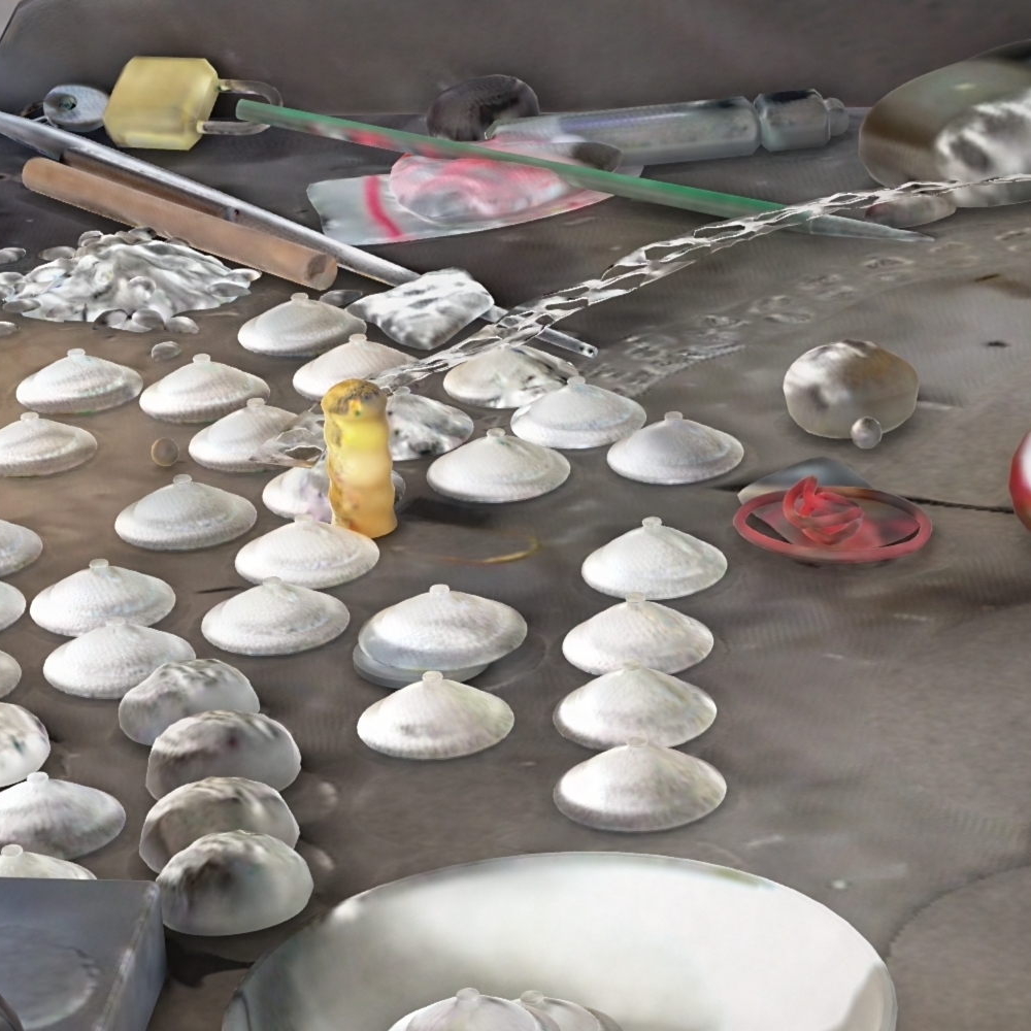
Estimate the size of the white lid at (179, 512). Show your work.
Real size ≈ 2.8 cm
Edges: (120, 512), (256, 512)
Size in the image = 256 − 120 = 136 px
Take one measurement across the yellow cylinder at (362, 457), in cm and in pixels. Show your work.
Real size ≈ 1.3 cm
Edges: (325, 461), (392, 455)
Size in the image = √((392 − 325)² + (461 − 455)²) = 67 px
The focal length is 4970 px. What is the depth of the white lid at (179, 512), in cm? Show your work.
Depth = focal length × real size ÷ size in the image = 4970 × 2.8 ÷ 136 = 102.3 cm
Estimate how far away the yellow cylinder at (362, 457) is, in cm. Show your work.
Depth = focal length × real size ÷ size in the image = 4970 × 1.3 ÷ 67 = 96.4 cm
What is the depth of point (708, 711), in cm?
91.2
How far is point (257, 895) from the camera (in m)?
0.85
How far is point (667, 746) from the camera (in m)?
0.90
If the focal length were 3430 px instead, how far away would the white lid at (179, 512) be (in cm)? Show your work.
Depth = focal length × real size ÷ size in the image = 3430 × 2.8 ÷ 136 = 70.6 cm
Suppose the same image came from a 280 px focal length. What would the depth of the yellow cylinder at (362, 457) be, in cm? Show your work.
Depth = focal length × real size ÷ size in the image = 280 × 1.3 ÷ 67 = 5.4 cm
